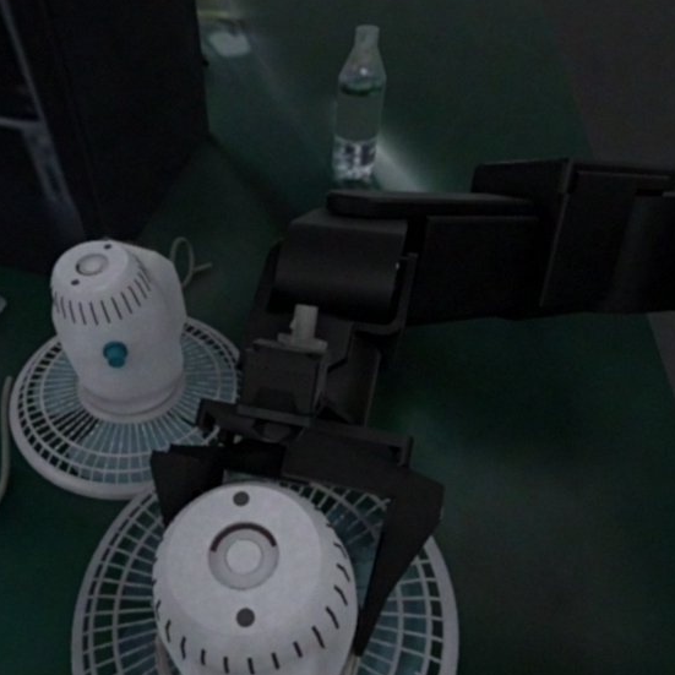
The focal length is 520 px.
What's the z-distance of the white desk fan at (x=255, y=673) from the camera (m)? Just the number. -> 0.151
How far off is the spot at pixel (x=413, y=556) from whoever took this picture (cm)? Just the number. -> 21.3
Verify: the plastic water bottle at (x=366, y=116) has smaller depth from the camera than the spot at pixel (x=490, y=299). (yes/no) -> No.
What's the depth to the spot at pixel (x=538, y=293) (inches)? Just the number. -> 15.6
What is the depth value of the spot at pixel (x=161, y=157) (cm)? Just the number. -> 76.5
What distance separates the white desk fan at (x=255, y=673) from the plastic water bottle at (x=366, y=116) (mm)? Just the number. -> 759
